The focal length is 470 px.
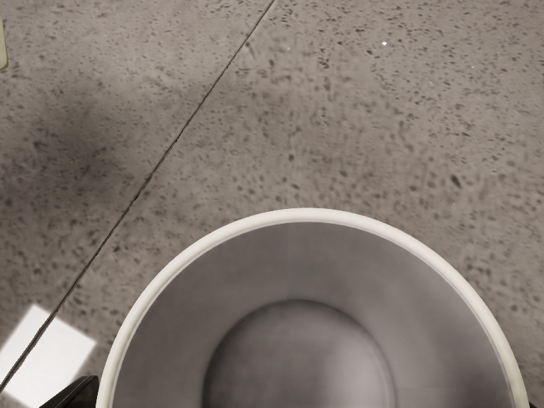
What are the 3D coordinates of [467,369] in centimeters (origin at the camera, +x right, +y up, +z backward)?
(4.5, -3.8, -10.6)

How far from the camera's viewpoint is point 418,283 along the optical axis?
109mm

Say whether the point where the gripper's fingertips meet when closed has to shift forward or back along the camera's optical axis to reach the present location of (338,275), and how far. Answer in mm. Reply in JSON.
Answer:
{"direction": "forward", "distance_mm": 23}

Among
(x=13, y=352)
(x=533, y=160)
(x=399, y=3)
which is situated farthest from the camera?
(x=399, y=3)

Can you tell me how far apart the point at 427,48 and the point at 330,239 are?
0.541 feet

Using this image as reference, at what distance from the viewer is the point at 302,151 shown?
0.713ft

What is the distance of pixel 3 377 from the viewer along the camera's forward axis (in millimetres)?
185

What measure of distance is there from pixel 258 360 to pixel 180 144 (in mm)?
104

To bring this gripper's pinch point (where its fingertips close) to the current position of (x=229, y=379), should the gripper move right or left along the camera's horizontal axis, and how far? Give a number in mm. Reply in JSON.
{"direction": "left", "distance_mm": 23}

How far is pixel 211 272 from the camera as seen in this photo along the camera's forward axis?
0.114m

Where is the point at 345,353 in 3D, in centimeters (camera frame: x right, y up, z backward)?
(2.8, -5.8, -18.0)

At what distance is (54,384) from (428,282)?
15.4cm

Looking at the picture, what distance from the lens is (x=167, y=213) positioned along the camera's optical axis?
0.682ft

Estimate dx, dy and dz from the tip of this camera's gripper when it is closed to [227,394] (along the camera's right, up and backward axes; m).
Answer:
(-0.023, -0.022, -0.058)

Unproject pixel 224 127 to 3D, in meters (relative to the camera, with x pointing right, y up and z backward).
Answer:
(-0.023, 0.036, -0.223)

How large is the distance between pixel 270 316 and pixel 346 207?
59mm

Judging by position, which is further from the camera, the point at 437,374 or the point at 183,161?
the point at 183,161

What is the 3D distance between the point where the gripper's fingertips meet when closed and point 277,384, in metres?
0.062

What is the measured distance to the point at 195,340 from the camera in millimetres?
145

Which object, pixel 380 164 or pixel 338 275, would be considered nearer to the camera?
pixel 338 275

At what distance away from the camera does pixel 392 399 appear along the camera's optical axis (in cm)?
17.2

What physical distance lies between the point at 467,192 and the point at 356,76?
77mm

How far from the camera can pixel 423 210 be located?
0.205 metres

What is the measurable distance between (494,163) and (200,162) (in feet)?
0.443

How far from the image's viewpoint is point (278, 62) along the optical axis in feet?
0.773

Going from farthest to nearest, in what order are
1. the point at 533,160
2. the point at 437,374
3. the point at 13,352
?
1. the point at 533,160
2. the point at 13,352
3. the point at 437,374

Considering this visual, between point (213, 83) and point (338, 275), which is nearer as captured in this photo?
point (338, 275)
